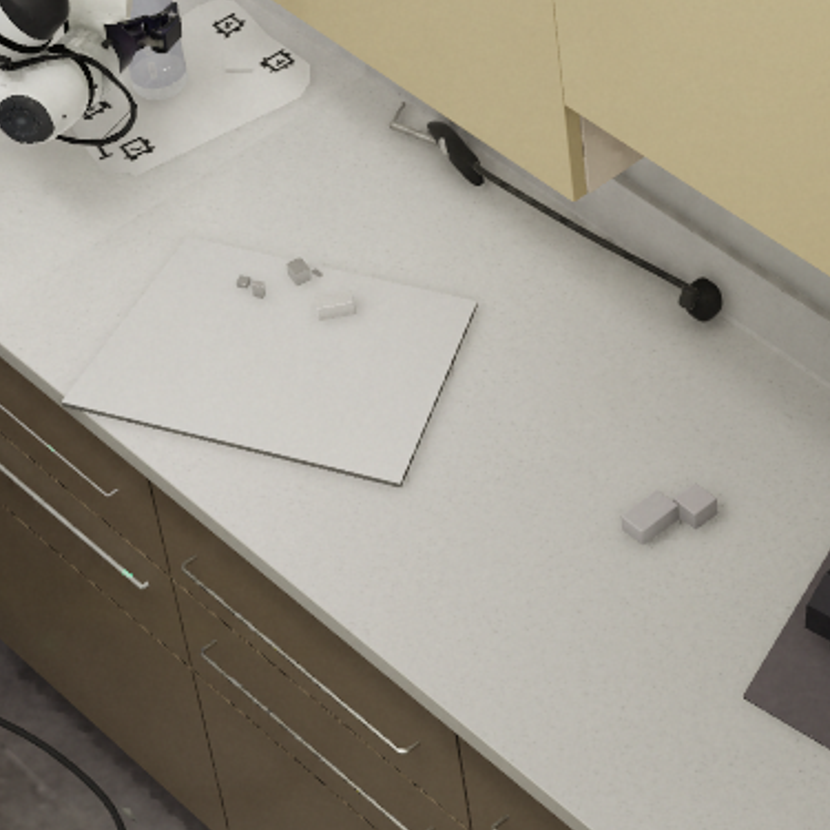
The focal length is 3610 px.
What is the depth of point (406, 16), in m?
3.689
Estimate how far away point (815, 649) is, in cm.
380.1
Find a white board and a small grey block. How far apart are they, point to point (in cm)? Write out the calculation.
White board: at (184, 341), depth ≈ 424.1 cm
Small grey block: at (696, 496), depth ≈ 394.9 cm
Difference across the image ≈ 60.3 cm
Depth difference = 424.1 - 394.9 = 29.2 cm
Distance = sqrt(difference across the image^2 + depth difference^2) = sqrt(60.3^2 + 29.2^2) = 67.0 cm
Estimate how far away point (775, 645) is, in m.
3.811
